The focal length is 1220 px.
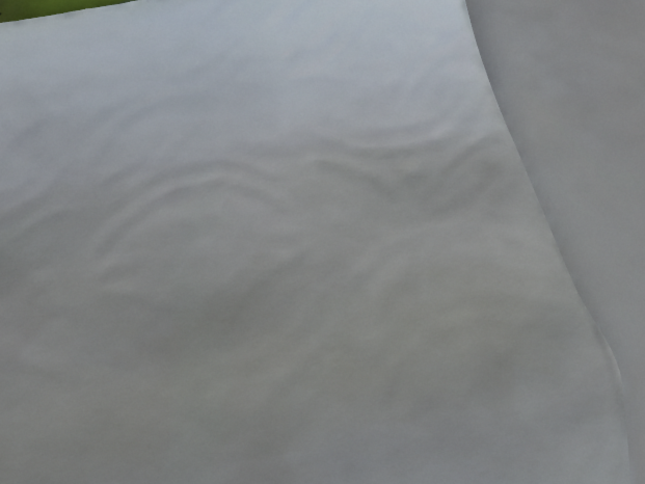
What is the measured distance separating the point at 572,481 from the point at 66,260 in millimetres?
122

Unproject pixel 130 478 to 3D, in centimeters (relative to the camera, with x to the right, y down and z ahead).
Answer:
(-3.8, 4.7, 24.2)

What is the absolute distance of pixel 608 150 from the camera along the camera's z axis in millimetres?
298

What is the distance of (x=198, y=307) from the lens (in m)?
0.27

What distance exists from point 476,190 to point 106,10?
10.3 cm

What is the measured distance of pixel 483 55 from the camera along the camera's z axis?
0.32 metres

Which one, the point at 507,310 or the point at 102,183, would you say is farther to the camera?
the point at 102,183

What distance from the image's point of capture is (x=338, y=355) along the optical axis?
0.26m

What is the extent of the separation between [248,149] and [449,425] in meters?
0.09

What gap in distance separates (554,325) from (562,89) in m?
0.08

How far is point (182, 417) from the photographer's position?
251 millimetres

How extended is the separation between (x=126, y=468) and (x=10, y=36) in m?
0.12

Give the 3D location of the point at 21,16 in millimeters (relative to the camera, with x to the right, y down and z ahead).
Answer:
(-78, -58, 315)

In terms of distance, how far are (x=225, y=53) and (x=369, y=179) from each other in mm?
50

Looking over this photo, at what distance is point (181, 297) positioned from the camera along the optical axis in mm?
271

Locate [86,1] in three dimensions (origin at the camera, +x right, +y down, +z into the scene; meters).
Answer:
(-0.060, -0.062, 0.311)

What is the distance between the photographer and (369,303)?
0.27m

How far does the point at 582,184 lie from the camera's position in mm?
291

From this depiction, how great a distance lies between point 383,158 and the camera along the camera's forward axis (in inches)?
11.60

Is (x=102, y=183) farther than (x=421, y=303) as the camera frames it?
Yes
